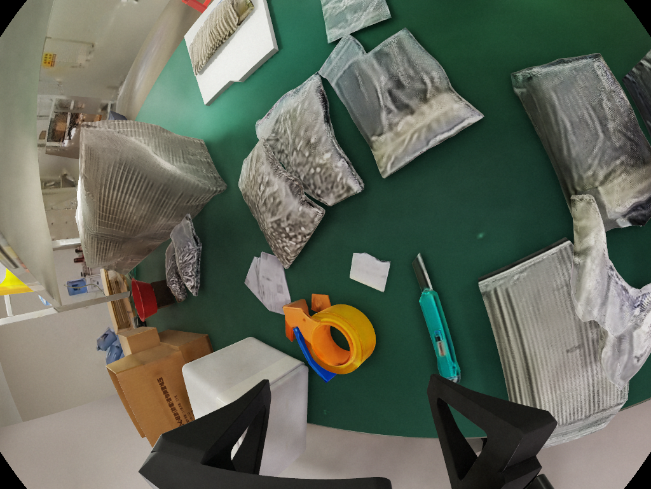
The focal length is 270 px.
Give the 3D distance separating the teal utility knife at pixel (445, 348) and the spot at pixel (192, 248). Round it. Around 61 cm.
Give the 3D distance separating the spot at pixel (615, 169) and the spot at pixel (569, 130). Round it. Around 7 cm.
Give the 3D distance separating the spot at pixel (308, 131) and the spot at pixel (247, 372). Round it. Around 42 cm.
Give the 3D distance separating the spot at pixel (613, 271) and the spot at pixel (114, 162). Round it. Around 79 cm.
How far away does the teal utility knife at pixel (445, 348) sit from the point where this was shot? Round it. Around 32 cm.
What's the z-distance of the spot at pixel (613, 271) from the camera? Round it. Around 15 cm.
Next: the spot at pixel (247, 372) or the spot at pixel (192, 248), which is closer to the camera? The spot at pixel (247, 372).
